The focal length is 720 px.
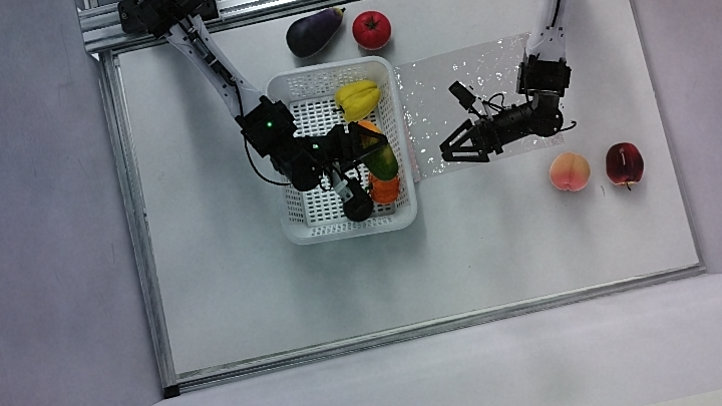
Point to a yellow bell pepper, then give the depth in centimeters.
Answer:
[353,96], 146.1 centimeters

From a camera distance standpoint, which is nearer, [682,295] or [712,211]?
[682,295]

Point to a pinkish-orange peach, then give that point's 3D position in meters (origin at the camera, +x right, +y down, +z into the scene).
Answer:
(574, 165), at (0.421, -0.073, 1.433)

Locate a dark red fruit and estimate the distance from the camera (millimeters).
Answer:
(620, 158), 1442 millimeters

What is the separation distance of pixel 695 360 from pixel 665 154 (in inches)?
36.89

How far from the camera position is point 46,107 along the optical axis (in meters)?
1.261

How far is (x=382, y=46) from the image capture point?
1.525m

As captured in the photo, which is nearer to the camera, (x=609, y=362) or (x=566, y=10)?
(x=609, y=362)

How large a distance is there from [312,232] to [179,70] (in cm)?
46.4

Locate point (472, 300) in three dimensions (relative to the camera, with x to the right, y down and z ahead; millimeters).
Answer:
(229, 200, 1486)

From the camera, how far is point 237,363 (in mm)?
2096

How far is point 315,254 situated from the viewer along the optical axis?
59.28 inches

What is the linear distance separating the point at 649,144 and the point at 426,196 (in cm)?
47.5

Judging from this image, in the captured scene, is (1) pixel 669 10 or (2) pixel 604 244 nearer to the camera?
(1) pixel 669 10

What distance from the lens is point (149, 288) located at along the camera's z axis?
1540 mm

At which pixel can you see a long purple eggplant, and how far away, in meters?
[323, 25], 1.495 meters

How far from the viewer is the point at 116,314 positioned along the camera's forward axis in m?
1.351

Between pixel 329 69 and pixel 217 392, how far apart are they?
664 millimetres

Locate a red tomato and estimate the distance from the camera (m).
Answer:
(375, 23), 1.492 m

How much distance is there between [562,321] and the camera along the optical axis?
122.1 cm

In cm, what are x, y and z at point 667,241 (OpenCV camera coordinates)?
(62.8, 7.8, 148.9)

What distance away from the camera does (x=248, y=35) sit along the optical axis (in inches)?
61.52
